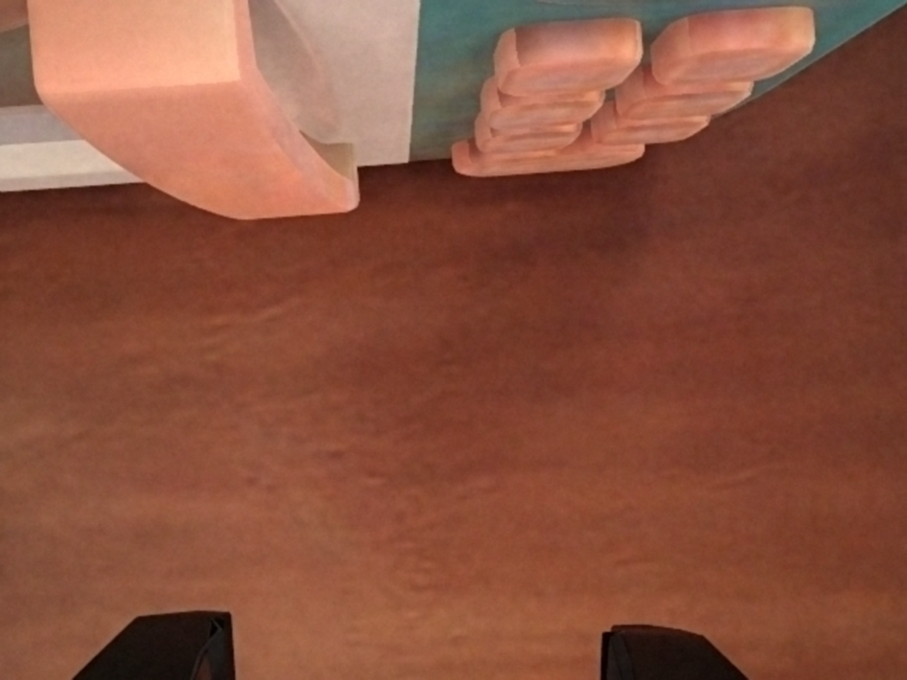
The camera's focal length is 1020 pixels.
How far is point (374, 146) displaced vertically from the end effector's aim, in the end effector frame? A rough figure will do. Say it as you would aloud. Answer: Four centimetres up
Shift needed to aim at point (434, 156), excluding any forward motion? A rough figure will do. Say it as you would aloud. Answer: Zero centimetres right, four centimetres up
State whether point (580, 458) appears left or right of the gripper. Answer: Right
